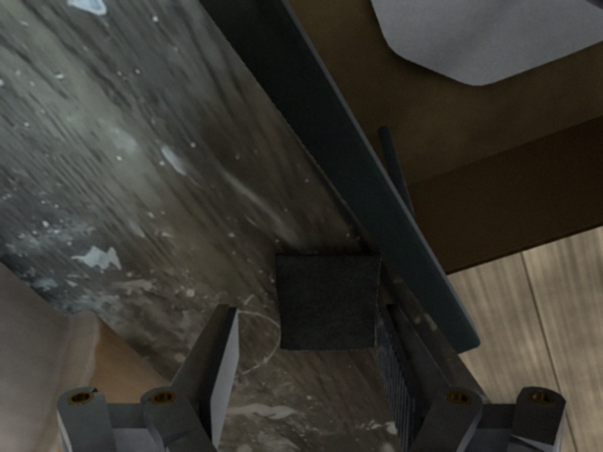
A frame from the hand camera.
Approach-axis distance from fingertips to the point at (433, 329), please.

0.6 inches

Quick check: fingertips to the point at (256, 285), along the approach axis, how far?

0.3 inches

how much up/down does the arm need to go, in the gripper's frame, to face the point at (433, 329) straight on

Down 0.3 inches

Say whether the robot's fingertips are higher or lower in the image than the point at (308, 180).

Lower

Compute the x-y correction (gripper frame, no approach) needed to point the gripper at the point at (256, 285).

Left 0.8 inches, up 0.5 inches

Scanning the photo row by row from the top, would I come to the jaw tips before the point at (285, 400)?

Yes

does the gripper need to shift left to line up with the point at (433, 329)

No

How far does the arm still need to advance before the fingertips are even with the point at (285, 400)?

1.2 inches

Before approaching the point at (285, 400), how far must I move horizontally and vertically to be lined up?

Left 0.4 inches, down 1.9 inches

